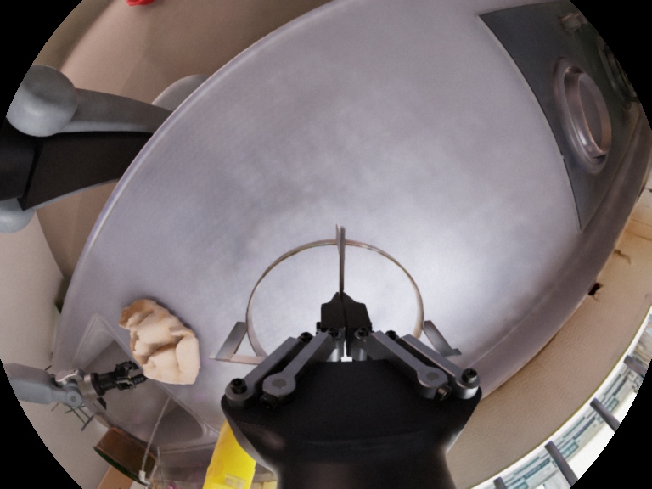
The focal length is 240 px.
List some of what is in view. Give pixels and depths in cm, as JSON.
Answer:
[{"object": "pan support", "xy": [245, 326], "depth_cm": 22.9}, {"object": "gas stove", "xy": [577, 151], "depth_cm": 21.4}]

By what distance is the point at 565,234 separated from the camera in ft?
0.878

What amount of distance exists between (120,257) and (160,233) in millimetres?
105

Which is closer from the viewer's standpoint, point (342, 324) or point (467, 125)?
point (342, 324)

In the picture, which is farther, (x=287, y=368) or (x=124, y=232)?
(x=124, y=232)

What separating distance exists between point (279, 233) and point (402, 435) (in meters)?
0.236

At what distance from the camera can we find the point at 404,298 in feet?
0.935

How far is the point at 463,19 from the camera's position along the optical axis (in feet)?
0.624

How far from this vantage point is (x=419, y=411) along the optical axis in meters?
0.059

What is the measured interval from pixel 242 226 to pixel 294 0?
53.26 inches

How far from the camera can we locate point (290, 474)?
37 mm

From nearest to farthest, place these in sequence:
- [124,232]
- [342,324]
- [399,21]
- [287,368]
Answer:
[287,368] → [342,324] → [399,21] → [124,232]

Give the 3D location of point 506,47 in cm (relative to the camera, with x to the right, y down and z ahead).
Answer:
(26.7, -29.2, 19.0)

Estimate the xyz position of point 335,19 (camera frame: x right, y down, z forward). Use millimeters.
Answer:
(12, -277, 200)

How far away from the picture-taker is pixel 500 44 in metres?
0.192

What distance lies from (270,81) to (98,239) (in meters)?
0.356

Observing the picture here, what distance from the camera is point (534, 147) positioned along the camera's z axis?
0.236 m

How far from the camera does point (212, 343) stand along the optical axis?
0.986 feet
